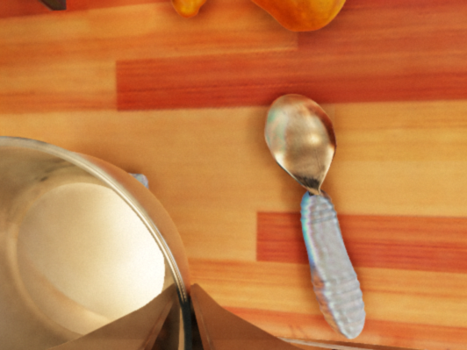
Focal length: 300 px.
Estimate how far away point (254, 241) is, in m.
0.172
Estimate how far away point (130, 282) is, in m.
0.135
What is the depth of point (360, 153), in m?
0.157
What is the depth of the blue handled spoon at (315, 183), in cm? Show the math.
Real size ≈ 12.6 cm
Opposite edges: (287, 94), (362, 329)
Apparent size = √((362 - 287)² + (329 - 94)²) = 247 px
Distance = focal length · real size / apparent size = 300 · 12.6 / 247 = 15.3 cm
